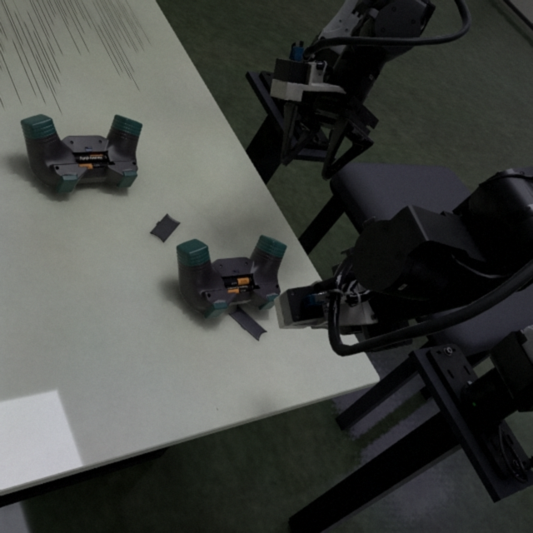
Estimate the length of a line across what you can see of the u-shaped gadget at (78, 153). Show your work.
Physical size ≈ 14.0 cm
Edge pixels: (27, 153), (135, 153)
Size in pixels = 135 - 27 = 108 px
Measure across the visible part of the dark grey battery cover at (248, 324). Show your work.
Physical size ≈ 4.5 cm
Edge pixels: (234, 311), (260, 335)
Size in pixels = sqrt((260 - 234)^2 + (335 - 311)^2) = 35 px
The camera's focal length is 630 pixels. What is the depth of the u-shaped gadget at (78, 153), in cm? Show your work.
Distance = focal length * physical size / size in pixels = 630 * 14.0 / 108 = 81.7 cm
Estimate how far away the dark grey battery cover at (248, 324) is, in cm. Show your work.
Distance = focal length * physical size / size in pixels = 630 * 4.5 / 35 = 81.0 cm
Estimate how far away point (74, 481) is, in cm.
102.6
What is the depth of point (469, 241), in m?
0.509
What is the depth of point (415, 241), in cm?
47.1
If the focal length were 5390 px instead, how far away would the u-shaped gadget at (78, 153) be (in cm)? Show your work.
Distance = focal length * physical size / size in pixels = 5390 * 14.0 / 108 = 698.7 cm
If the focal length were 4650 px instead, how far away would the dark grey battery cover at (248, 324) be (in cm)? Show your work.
Distance = focal length * physical size / size in pixels = 4650 * 4.5 / 35 = 597.9 cm
